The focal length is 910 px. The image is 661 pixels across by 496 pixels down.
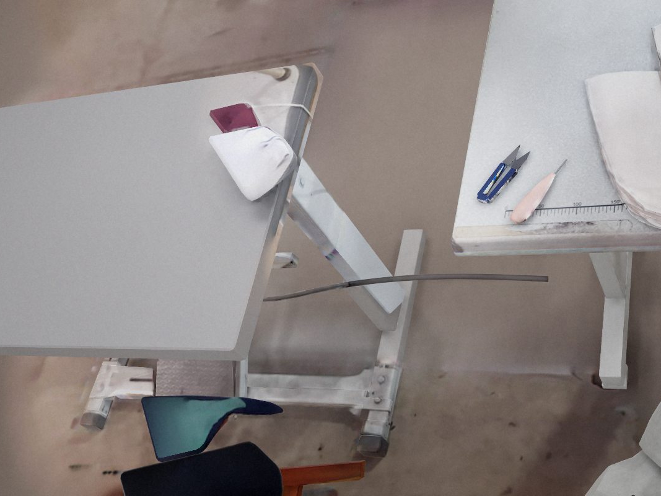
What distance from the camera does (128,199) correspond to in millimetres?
1661

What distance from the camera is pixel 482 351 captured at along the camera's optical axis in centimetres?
207.4

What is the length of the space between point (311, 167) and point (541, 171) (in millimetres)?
1342

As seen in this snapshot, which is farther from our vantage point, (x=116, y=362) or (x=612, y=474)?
(x=116, y=362)

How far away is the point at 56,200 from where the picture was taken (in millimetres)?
1748

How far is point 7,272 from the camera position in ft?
5.565

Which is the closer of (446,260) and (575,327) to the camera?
(575,327)

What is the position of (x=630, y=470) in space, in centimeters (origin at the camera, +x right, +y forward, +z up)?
(28.8, 87.5, -21.4)

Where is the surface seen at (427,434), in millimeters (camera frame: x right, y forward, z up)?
(214, 2023, -414)

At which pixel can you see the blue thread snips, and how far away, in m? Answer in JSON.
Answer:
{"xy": [508, 159], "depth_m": 1.351}

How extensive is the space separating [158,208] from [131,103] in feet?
0.997

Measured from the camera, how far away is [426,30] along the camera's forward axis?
2714mm

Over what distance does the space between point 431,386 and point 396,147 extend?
28.93 inches

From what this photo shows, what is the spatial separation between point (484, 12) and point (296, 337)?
1.108 meters

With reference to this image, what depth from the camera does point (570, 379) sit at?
195.1 cm

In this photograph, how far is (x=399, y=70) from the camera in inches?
105.14

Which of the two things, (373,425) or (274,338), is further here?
(274,338)

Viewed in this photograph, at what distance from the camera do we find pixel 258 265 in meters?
1.452
